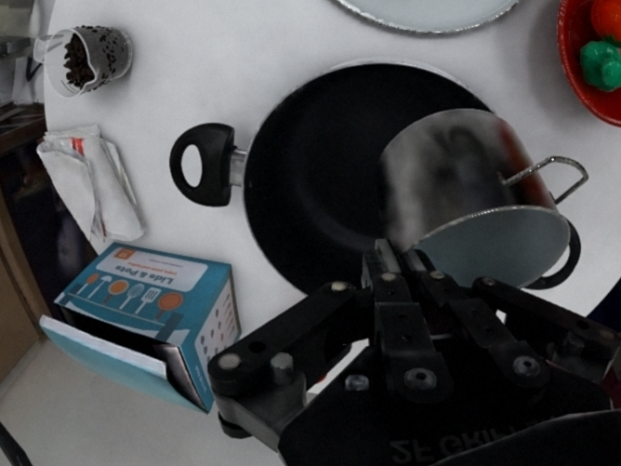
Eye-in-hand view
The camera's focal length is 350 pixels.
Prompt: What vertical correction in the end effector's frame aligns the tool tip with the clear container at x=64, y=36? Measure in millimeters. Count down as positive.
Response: -172

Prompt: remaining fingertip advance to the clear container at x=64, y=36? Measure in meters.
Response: 0.197

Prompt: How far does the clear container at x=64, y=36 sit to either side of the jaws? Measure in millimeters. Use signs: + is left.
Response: 326

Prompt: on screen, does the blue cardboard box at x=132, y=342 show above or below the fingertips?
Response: Below

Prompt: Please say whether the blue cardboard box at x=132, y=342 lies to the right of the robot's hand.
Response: Nope

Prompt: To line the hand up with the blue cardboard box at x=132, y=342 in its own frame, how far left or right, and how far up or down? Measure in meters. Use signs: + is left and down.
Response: 0.266, 0.199

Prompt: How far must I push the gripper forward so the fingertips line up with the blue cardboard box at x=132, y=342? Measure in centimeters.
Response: 15.5

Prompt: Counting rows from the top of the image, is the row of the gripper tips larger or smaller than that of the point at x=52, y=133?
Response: Larger

